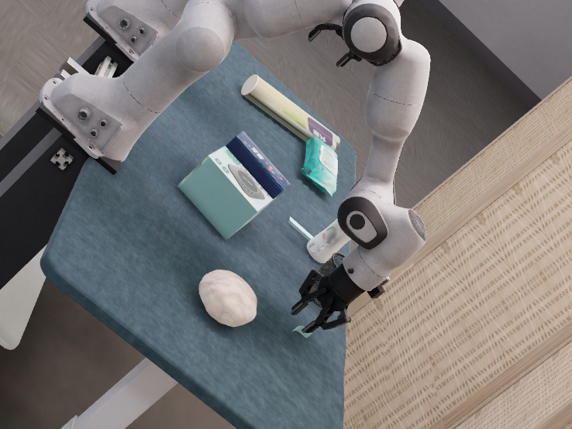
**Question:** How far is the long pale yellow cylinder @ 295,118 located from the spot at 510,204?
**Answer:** About 0.67 meters apart.

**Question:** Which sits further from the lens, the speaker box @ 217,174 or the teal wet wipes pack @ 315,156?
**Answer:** The teal wet wipes pack is further.

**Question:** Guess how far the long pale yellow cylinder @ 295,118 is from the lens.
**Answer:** About 3.60 meters from the camera.

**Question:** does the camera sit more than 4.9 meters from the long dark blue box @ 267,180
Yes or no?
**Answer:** no

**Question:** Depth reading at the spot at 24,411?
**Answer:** Maybe 3.32 meters.

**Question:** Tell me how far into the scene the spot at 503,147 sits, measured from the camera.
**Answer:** The depth is 4.17 meters.

